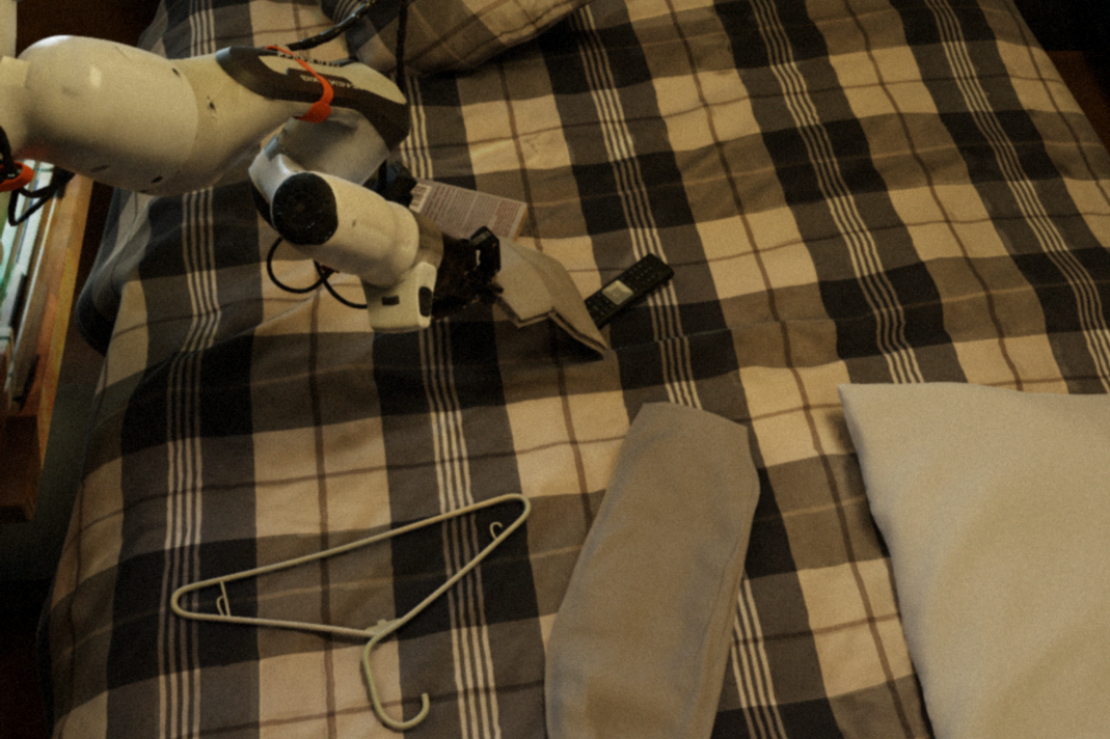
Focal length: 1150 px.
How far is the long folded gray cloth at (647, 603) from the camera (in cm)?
132.6
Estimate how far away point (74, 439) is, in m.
1.865
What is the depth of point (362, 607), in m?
1.311
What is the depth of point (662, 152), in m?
1.801
